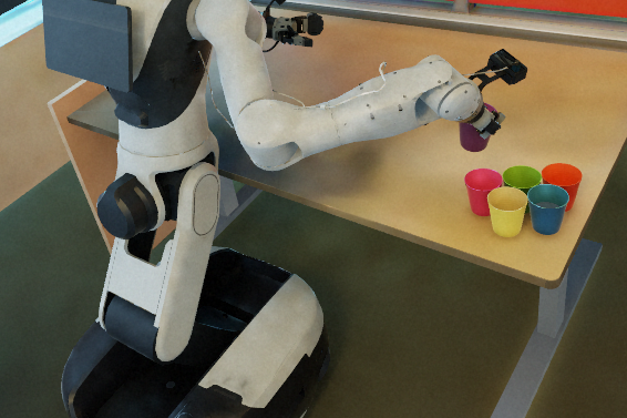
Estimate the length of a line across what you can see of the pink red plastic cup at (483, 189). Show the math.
Physical size ≈ 10.3 cm
Edge pixels: (483, 168), (483, 215)
Apparent size = 215 - 168 = 47 px
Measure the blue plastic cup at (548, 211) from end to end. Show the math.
Physical size ≈ 10.5 cm
Edge pixels: (548, 184), (548, 235)
Apparent size = 235 - 184 = 51 px
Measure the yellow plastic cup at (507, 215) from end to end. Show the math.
Physical size ≈ 10.4 cm
Edge pixels: (507, 187), (507, 237)
Apparent size = 237 - 187 = 50 px
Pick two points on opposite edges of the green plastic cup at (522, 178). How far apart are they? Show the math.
Physical size ≈ 7.6 cm
Edge pixels: (504, 171), (538, 185)
Apparent size = √((538 - 504)² + (185 - 171)²) = 37 px
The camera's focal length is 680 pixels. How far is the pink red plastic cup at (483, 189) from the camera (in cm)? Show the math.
Depth = focal length × physical size / apparent size = 680 × 10.3 / 47 = 149.0 cm
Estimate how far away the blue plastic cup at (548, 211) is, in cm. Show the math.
Depth = focal length × physical size / apparent size = 680 × 10.5 / 51 = 140.0 cm
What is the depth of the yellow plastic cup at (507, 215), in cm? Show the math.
Depth = focal length × physical size / apparent size = 680 × 10.4 / 50 = 141.4 cm
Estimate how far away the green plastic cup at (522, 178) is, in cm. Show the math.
Depth = focal length × physical size / apparent size = 680 × 7.6 / 37 = 139.7 cm
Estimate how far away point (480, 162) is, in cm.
164.8
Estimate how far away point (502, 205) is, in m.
1.453
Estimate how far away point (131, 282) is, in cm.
173.2
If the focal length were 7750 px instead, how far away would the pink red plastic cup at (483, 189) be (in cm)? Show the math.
Depth = focal length × physical size / apparent size = 7750 × 10.3 / 47 = 1698.4 cm
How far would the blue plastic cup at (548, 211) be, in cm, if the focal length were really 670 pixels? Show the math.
Depth = focal length × physical size / apparent size = 670 × 10.5 / 51 = 137.9 cm
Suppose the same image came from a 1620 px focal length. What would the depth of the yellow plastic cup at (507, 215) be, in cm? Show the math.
Depth = focal length × physical size / apparent size = 1620 × 10.4 / 50 = 337.0 cm
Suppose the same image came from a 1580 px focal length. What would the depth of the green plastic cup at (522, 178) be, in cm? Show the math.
Depth = focal length × physical size / apparent size = 1580 × 7.6 / 37 = 324.5 cm
